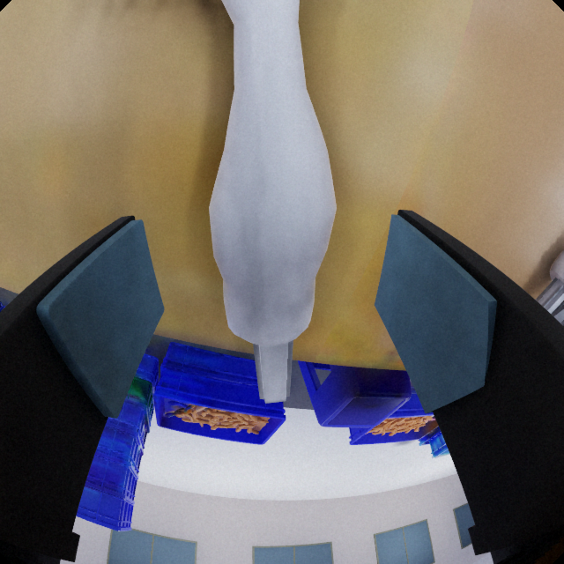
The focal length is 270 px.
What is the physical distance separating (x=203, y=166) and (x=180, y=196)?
0.017 meters

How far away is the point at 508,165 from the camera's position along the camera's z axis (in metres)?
0.093

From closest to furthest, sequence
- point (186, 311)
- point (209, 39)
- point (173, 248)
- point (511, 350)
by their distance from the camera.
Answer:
point (511, 350)
point (209, 39)
point (173, 248)
point (186, 311)

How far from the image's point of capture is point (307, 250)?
0.083 m

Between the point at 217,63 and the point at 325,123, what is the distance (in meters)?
0.047

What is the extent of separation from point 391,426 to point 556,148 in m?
1.689

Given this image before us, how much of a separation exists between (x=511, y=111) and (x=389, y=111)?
7.0cm

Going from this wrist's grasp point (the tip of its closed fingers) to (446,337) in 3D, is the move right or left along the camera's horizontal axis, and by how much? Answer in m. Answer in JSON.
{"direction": "right", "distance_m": 0.033}

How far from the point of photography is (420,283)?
50 mm

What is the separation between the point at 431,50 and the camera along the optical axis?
67 millimetres

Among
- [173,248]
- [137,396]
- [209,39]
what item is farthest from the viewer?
[137,396]

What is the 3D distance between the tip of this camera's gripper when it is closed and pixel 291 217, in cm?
1.7

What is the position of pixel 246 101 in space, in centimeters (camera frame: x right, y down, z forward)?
(-1.0, -4.9, 6.1)

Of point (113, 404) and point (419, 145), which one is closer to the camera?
point (113, 404)

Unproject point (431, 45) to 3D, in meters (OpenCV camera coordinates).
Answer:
(0.059, -0.094, 0.065)

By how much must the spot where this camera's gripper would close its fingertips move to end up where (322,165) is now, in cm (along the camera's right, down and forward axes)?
(1.6, -3.0, 0.5)

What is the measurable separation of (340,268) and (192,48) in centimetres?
11.7

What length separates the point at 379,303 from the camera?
0.239ft

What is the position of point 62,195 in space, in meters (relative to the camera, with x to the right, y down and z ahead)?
(-0.109, -0.043, 0.097)

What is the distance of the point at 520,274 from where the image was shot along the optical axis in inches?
5.31

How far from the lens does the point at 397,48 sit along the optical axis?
0.068m

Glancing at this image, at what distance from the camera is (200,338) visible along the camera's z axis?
0.513 feet

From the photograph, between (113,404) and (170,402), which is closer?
(113,404)

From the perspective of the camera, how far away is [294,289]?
0.093 meters

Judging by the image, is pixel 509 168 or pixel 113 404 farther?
pixel 509 168

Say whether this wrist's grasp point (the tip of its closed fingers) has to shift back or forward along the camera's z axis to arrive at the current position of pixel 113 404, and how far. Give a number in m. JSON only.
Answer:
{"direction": "back", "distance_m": 0.027}

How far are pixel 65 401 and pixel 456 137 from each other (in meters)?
0.151
